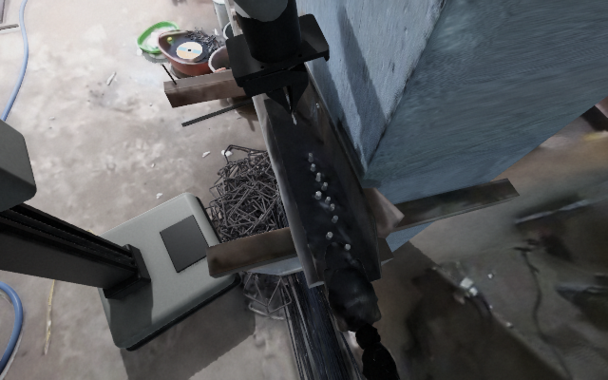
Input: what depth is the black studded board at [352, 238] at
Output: Approx. 31.1 centimeters
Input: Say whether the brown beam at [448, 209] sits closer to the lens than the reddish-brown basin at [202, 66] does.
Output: Yes
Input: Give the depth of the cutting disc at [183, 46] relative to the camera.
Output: Approx. 175.4 centimeters
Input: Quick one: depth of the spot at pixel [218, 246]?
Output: Approx. 40.9 centimeters
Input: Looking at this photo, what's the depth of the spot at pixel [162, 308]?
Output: Approx. 99.4 centimeters
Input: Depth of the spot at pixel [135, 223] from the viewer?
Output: Approx. 113.4 centimeters
